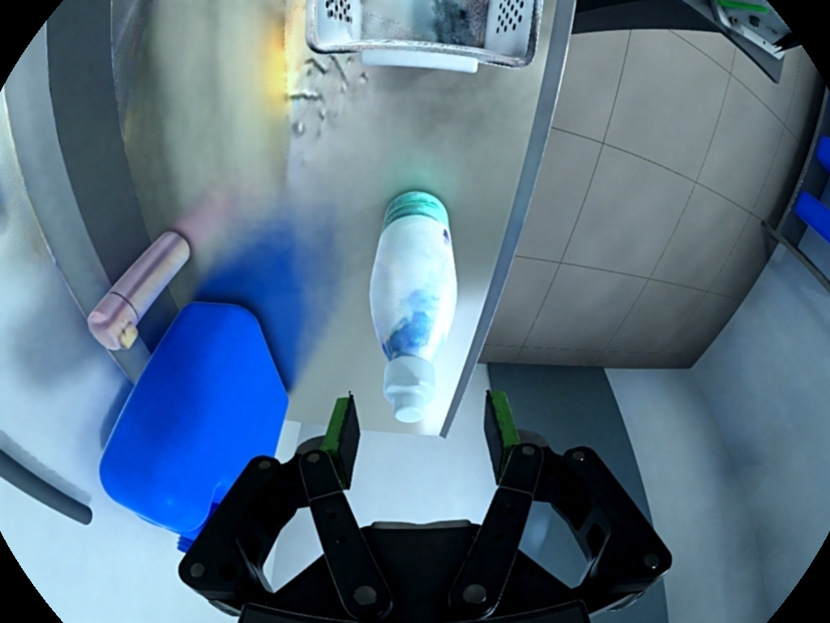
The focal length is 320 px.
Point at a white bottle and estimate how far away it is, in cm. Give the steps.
Position in the image: (425, 259)
Endpoints: (372, 275), (456, 279)
Size in pixels = sqrt((456 - 372)**2 + (279 - 275)**2) = 84 px
Physical size ~ 7.0 cm
Depth = focal length * physical size / size in pixels = 320 * 7.0 / 84 = 26.7 cm
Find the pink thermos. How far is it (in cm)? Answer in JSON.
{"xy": [156, 272], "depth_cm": 34.2}
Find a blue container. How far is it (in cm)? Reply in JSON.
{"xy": [158, 472], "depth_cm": 26.0}
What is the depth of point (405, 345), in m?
0.22
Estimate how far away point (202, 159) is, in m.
0.33
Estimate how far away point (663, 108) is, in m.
0.89
